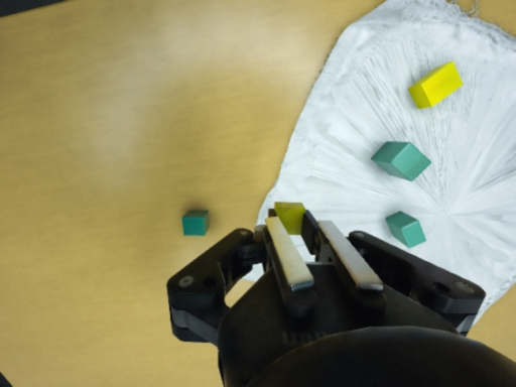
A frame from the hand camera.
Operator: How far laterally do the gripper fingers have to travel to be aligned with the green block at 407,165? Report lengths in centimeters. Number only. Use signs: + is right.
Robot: +14.0
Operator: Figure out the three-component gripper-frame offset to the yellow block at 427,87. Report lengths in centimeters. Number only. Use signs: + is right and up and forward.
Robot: +15.9, +12.4, +7.2
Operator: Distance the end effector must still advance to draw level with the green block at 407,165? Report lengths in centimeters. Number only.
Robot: 5.1
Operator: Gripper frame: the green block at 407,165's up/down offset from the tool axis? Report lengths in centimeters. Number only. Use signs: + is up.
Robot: +4.1
